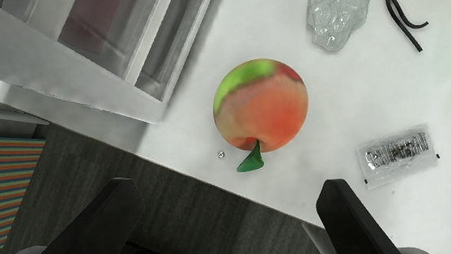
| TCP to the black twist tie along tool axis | 13.8 centimetres |
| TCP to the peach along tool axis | 4.1 centimetres |
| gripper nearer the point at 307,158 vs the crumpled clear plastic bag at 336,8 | the point at 307,158 |
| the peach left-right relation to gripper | right |
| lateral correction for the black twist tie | 18.3 centimetres to the right |
